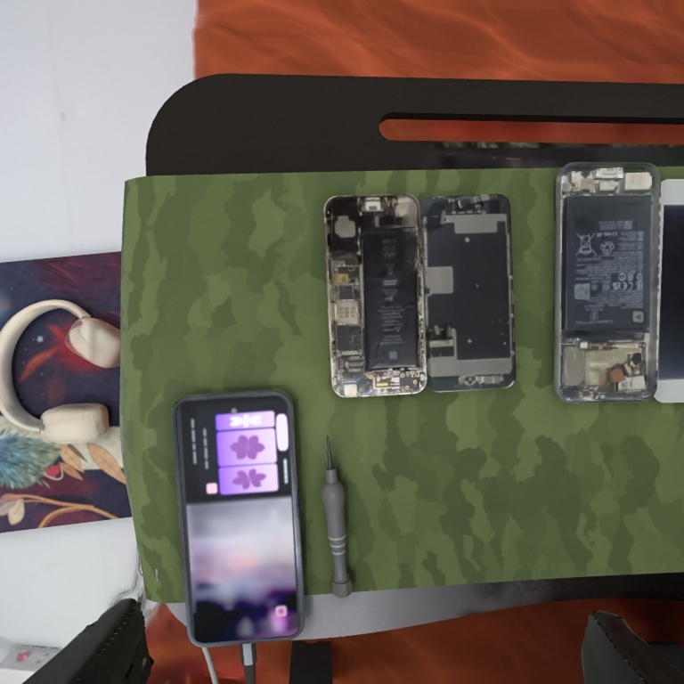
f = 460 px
Centering the claw on the grey charging plug near (245, 658) means moving it 7.5 centimetres left and 23.7 centimetres down.
To line the gripper up with the open dark phone near (595, 240), it should move 16.3 centimetres right and 3.2 centimetres up.
The fingertips would come level with the grey precision screwdriver near (337, 537) after a forward move of 17.9 centimetres.
The distance from the fingertips to the open phone near (390, 308) is 24.2 centimetres.
